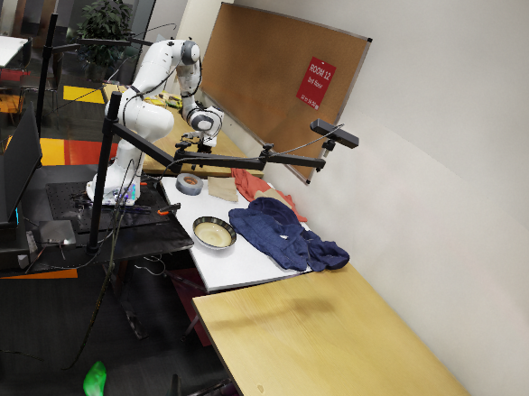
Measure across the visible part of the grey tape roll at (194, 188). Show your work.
Real size ≈ 14.4 cm
Edges: (176, 180), (202, 188)
Apparent size = sqrt((202 - 176)^2 + (188 - 180)^2) = 27 px
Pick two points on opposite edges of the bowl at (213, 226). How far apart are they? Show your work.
Real size ≈ 18.9 cm
Edges: (194, 232), (236, 232)
Apparent size = 236 - 194 = 42 px
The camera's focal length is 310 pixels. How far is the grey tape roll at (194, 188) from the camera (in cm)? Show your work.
Depth = focal length * real size / apparent size = 310 * 14.4 / 27 = 165.3 cm
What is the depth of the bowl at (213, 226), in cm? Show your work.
Depth = focal length * real size / apparent size = 310 * 18.9 / 42 = 139.5 cm
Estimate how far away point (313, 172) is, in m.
1.774
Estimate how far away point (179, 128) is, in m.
2.384
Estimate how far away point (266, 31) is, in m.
2.203
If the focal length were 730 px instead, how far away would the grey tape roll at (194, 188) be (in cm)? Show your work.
Depth = focal length * real size / apparent size = 730 * 14.4 / 27 = 389.3 cm
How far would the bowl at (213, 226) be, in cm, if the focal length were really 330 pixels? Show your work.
Depth = focal length * real size / apparent size = 330 * 18.9 / 42 = 148.5 cm
